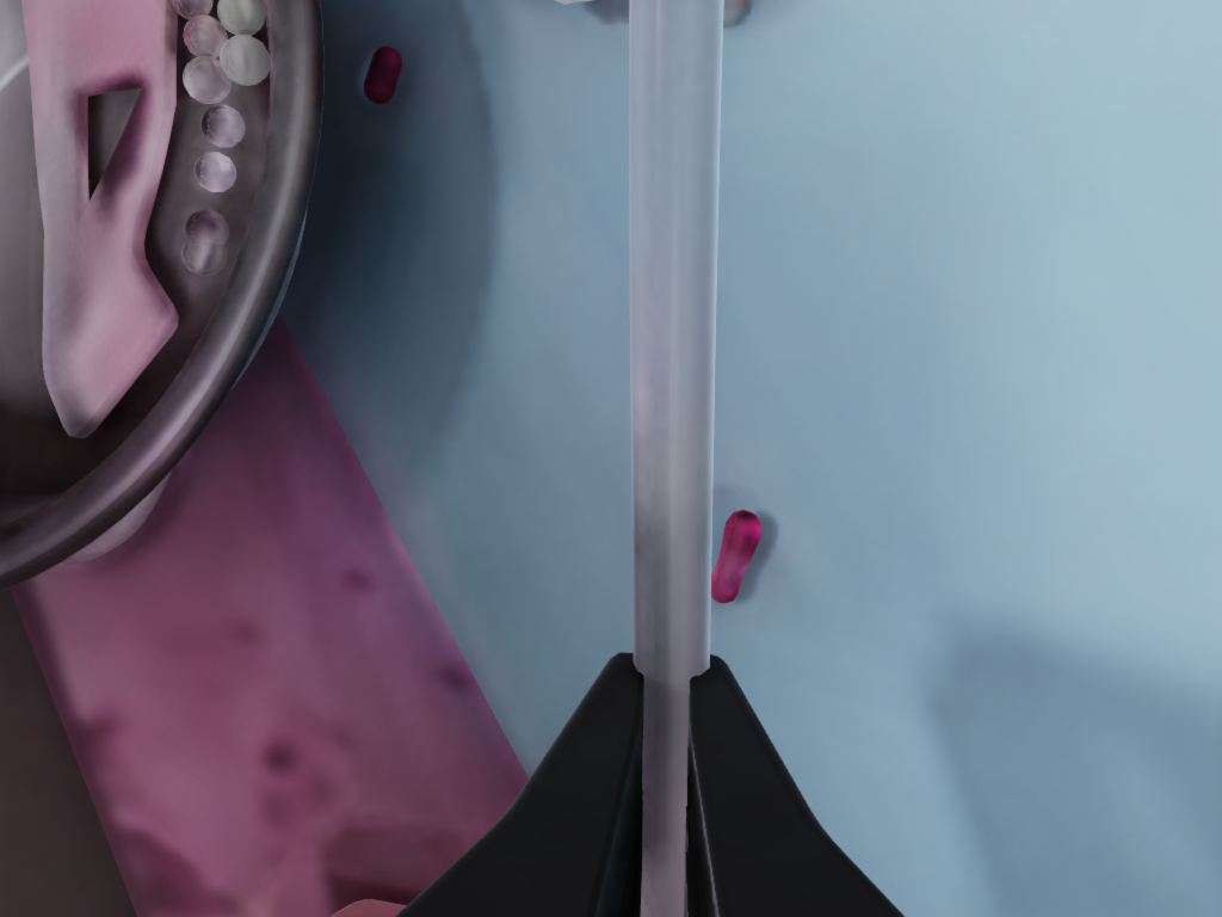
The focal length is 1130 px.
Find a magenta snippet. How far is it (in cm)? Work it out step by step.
Location: (724, 578)
Endpoints: (723, 602), (748, 511)
Size in pixels = √((748 - 723)² + (602 - 511)²) = 94 px
Actual size ≈ 1.4 cm
Depth = focal length × actual size / size in pixels = 1130 × 1.4 / 94 = 16.8 cm
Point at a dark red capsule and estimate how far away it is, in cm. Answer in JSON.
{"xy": [383, 75], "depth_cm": 19.3}
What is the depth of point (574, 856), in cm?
7.0
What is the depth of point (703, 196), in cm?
8.7
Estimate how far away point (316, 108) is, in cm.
16.1
